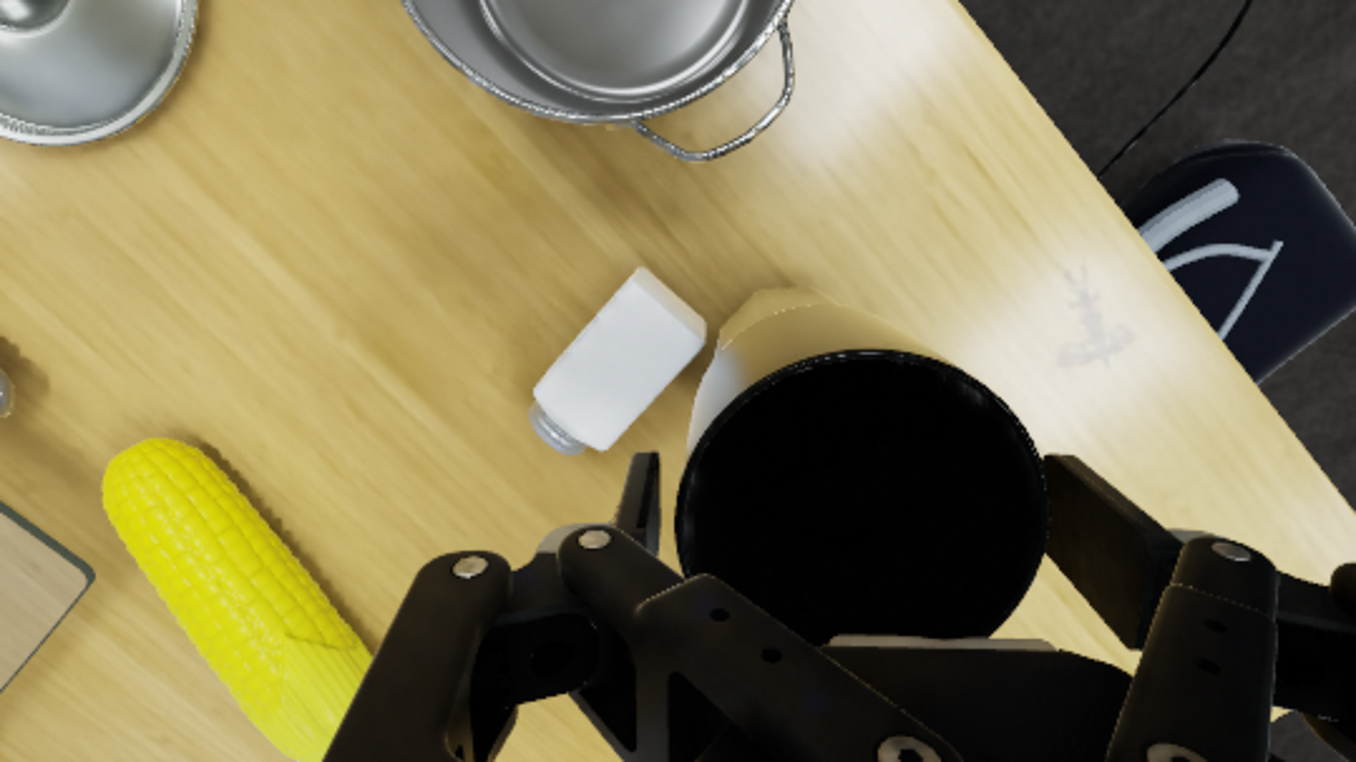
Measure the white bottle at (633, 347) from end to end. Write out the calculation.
True size: about 6.2 cm
Edges: (561, 430), (678, 297)
Apparent size = sqrt((678 - 561)^2 + (430 - 297)^2) = 177 px
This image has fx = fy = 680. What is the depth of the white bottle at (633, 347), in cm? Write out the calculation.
Depth = focal length * true size / apparent size = 680 * 6.2 / 177 = 23.8 cm
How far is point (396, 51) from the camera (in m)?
0.241
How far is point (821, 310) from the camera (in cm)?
17.1
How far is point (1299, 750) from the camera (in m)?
1.280
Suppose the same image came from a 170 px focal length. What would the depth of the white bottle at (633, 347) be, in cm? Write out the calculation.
Depth = focal length * true size / apparent size = 170 * 6.2 / 177 = 6.0 cm
